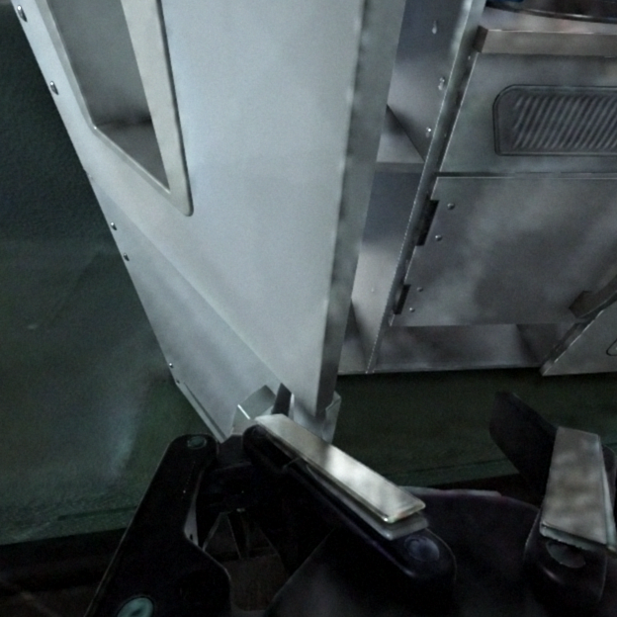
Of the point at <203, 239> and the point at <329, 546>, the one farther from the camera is the point at <203, 239>.
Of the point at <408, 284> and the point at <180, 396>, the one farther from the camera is the point at <180, 396>.
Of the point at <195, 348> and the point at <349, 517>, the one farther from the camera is the point at <195, 348>.
